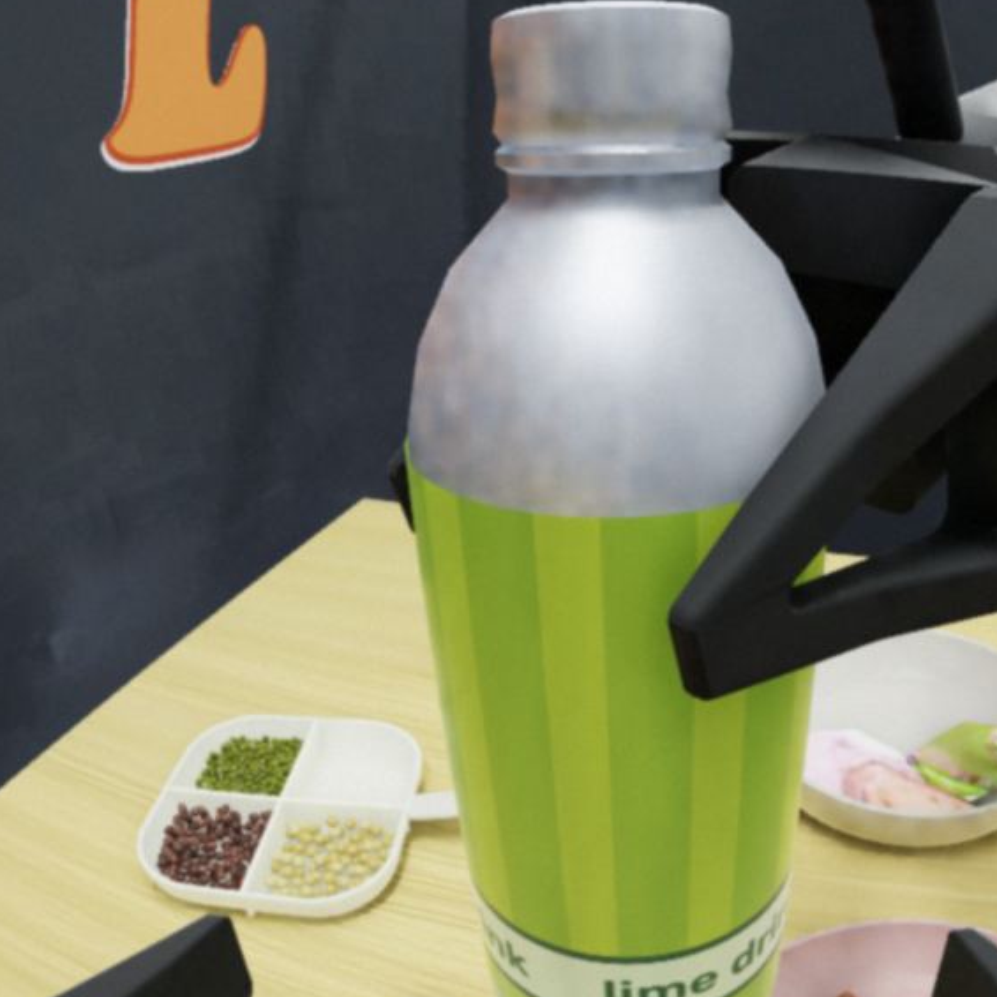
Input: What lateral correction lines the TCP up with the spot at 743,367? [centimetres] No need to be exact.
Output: Right by 2 centimeters
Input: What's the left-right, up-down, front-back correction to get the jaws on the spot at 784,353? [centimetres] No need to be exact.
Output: Right by 2 centimeters; up by 7 centimeters; forward by 3 centimeters
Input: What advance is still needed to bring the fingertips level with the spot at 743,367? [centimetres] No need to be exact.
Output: About 3 centimeters
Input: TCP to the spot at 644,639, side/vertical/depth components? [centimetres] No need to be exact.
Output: Right by 1 centimeter; up by 4 centimeters; forward by 2 centimeters
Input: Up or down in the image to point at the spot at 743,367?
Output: Up
